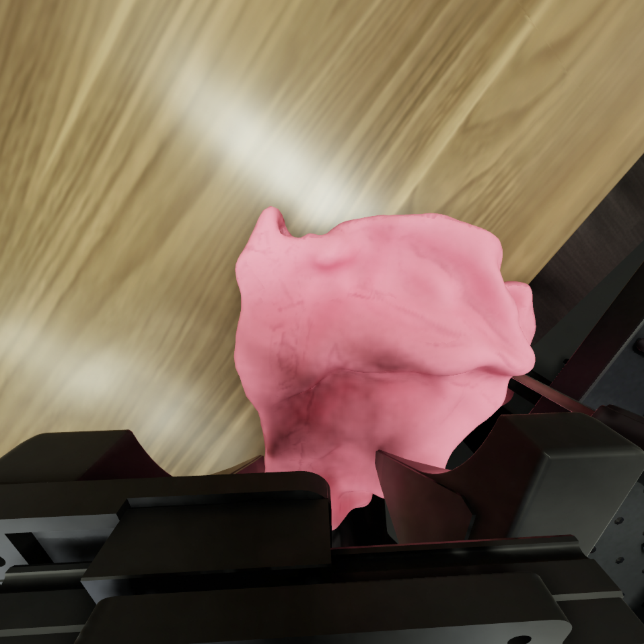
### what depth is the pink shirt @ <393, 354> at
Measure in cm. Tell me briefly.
Depth: 11.2 cm.

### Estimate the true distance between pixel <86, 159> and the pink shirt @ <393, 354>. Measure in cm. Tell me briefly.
It comes to 19.8 cm.

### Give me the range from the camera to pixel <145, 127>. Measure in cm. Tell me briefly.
Looks like 13.2 cm.

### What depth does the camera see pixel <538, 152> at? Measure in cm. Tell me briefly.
The depth is 14.6 cm.

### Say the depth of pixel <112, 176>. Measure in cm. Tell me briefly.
The depth is 13.7 cm.

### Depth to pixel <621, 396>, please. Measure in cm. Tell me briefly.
Pixel <621, 396> sits about 13.6 cm away.

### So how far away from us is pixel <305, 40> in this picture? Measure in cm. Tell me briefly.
It's roughly 12.7 cm from the lens.

